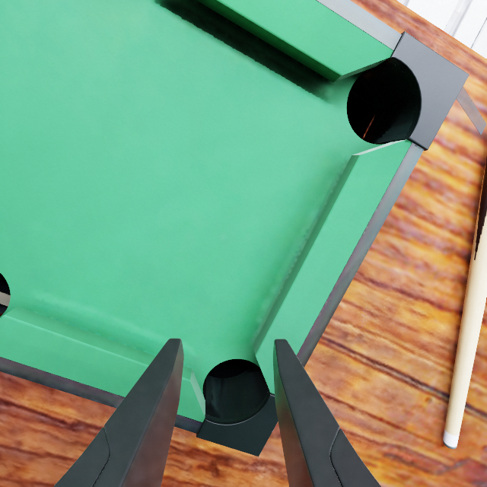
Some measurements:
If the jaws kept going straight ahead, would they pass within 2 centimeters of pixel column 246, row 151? No.
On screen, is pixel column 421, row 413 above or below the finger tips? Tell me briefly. In the image, pixel column 421, row 413 is below the finger tips.
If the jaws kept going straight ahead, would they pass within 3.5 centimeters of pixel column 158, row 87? No.
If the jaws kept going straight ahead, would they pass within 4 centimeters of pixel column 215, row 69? No.
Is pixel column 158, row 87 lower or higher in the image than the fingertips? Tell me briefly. Pixel column 158, row 87 is higher in the image.
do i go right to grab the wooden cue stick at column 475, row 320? Yes.
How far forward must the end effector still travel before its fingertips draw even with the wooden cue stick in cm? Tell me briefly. Something like 10.5 centimeters.
